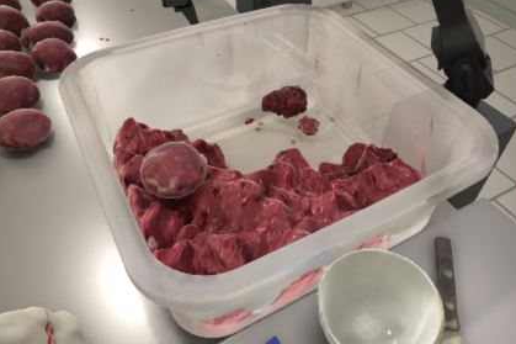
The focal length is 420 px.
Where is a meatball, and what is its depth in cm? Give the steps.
Pixel: (48, 54)
Endpoints: (38, 67), (65, 43)
Size in pixels = √((65 - 38)² + (67 - 43)²) = 36 px
Physical size ≈ 6.2 cm
Distance = focal length · physical size / size in pixels = 420 · 6.2 / 36 = 72.3 cm
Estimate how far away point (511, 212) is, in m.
1.664
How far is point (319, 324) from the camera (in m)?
0.395
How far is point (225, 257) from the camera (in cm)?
39.8
